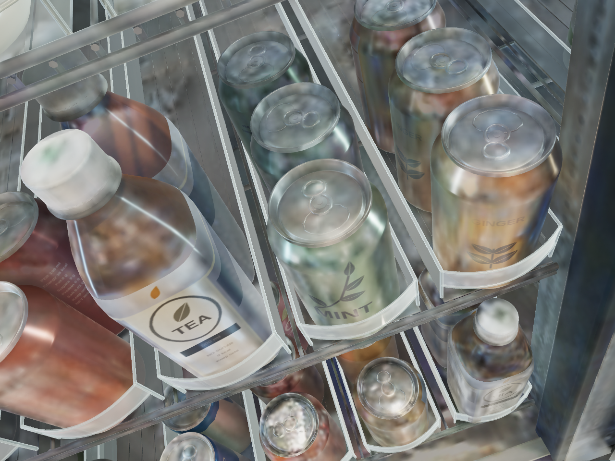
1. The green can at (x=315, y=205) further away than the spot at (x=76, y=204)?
yes
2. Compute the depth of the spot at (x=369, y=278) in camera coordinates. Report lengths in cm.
~26.1 cm
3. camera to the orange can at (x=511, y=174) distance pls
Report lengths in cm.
~23.0 cm
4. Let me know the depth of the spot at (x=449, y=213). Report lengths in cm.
~26.9 cm
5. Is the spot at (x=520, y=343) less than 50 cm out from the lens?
yes
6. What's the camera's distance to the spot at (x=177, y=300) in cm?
~23.1 cm
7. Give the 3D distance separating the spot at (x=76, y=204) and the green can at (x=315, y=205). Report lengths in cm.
~11.2 cm
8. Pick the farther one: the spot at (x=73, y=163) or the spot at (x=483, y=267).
the spot at (x=483, y=267)
